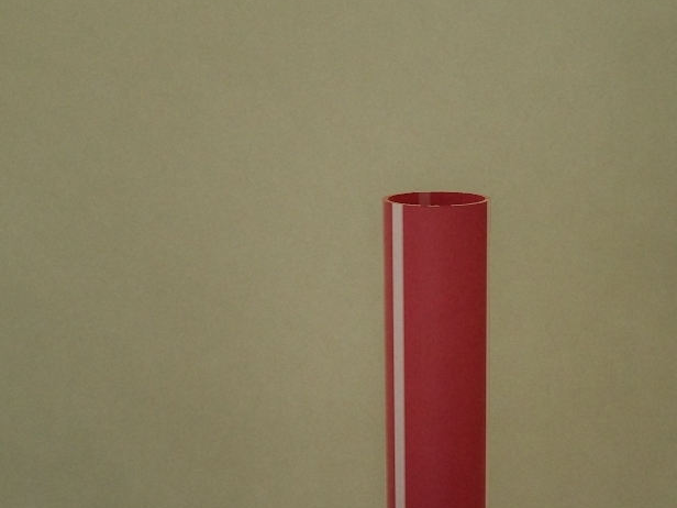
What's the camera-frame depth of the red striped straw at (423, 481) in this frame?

0.077m

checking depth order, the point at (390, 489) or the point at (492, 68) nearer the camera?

The point at (390, 489)

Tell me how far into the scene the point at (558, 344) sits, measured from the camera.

0.147m

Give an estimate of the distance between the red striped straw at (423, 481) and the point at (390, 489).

0.003m

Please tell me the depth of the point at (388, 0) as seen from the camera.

0.144m

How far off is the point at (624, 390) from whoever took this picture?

0.147m

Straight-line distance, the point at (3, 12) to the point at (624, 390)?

0.079m

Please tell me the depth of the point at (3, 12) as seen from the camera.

0.147m

